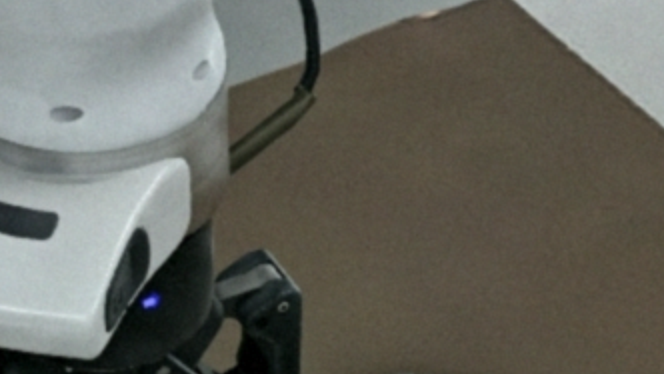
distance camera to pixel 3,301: 0.637 m
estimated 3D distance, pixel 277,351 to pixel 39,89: 0.185 m
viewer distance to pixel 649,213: 1.205 m
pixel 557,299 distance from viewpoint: 1.147 m
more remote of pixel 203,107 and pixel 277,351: Pixel 277,351
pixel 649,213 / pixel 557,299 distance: 0.094 m
